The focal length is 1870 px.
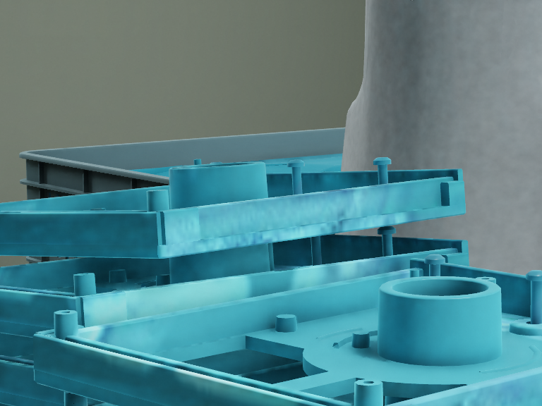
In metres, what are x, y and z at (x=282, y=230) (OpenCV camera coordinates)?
(0.003, 0.006, 0.440)

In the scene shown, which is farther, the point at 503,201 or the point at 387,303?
the point at 503,201

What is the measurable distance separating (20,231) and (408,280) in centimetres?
9.9

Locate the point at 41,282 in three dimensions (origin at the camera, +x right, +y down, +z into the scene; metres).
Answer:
(-0.062, 0.021, 0.504)

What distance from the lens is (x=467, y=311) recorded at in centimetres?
38.1

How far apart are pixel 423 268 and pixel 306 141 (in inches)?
69.60

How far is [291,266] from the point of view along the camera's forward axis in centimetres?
52.9

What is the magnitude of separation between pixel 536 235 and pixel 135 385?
48.3 centimetres

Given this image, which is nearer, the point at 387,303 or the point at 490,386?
the point at 490,386

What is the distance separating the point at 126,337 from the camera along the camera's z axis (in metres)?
0.393

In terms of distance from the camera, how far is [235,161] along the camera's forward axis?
2.163 metres

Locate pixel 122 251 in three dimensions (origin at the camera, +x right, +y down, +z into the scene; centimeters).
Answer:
(-3.3, 1.1, 42.0)

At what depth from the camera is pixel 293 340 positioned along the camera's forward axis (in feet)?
1.338

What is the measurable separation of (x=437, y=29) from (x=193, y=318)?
1.440 ft

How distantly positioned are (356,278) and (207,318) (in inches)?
1.89

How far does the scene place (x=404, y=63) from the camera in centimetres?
83.4

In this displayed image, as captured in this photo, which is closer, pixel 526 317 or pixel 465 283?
pixel 465 283

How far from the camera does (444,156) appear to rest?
824 millimetres

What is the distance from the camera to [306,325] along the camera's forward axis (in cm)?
42.3

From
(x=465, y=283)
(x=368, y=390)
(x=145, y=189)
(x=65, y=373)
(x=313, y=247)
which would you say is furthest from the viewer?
(x=145, y=189)

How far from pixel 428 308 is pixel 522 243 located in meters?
0.446

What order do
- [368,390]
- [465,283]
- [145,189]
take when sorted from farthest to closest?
[145,189] → [465,283] → [368,390]

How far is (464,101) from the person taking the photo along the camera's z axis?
32.30 inches
